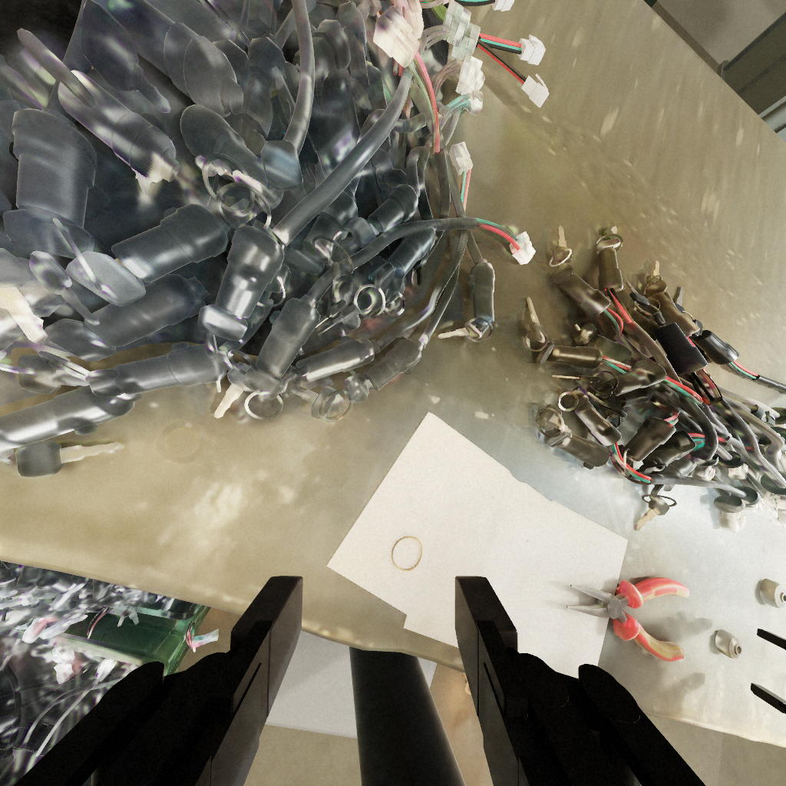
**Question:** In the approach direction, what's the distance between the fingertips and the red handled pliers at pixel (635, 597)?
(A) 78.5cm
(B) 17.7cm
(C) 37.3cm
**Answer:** (B) 17.7cm

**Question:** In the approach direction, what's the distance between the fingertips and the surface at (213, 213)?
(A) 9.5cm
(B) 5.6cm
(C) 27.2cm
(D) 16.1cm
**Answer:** (B) 5.6cm

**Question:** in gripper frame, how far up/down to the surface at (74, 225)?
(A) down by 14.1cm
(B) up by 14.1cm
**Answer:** (B) up by 14.1cm

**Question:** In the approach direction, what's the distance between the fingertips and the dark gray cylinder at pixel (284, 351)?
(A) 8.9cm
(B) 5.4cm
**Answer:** (A) 8.9cm

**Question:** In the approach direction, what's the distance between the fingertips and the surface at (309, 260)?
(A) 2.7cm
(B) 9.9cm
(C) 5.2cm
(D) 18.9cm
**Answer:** (B) 9.9cm

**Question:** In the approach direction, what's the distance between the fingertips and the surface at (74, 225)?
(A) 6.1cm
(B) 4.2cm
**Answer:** (B) 4.2cm

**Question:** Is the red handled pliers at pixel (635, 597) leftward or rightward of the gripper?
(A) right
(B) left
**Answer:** (A) right

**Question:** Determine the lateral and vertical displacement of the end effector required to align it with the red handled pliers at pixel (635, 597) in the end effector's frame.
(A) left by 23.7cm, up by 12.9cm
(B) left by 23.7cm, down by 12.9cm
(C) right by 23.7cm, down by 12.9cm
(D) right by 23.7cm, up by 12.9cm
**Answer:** (C) right by 23.7cm, down by 12.9cm

